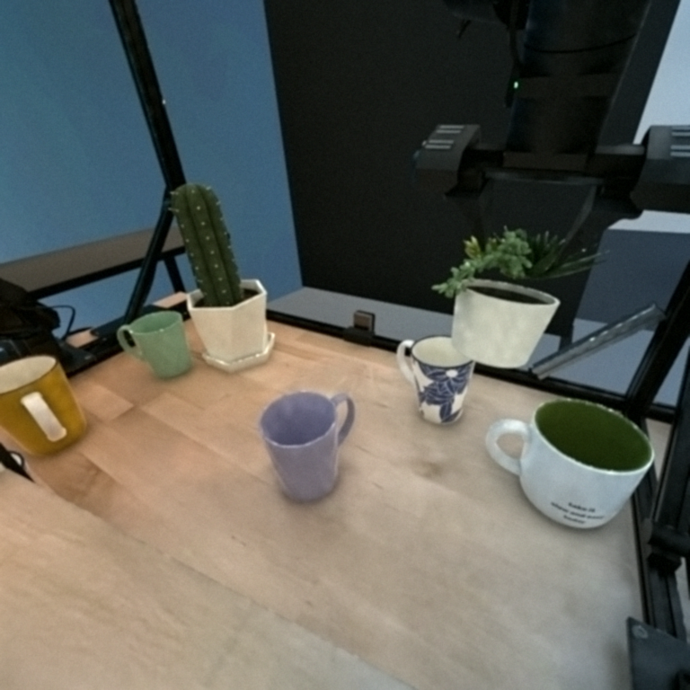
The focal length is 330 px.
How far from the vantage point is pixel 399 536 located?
345 mm

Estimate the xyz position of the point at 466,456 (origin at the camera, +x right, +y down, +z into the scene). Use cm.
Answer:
(15.4, 14.2, 42.4)

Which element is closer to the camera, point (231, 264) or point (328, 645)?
point (328, 645)

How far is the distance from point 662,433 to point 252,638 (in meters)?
0.536

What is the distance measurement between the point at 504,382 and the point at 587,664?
35.0 cm

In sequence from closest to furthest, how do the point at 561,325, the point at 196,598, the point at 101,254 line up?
the point at 196,598 → the point at 101,254 → the point at 561,325

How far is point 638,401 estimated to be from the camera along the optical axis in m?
0.435

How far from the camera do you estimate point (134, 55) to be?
0.602 meters

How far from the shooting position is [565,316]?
75.67 inches

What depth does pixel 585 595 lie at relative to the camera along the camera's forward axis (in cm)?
29.2

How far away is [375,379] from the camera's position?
57.1 centimetres

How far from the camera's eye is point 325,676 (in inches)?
5.83

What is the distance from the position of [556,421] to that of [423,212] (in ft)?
6.380

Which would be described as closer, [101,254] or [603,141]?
[101,254]

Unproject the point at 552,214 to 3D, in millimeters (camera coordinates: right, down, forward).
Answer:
(1070, -676, 1729)

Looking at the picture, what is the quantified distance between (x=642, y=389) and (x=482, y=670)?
37.5 centimetres

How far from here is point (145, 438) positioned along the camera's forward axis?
48.6 centimetres
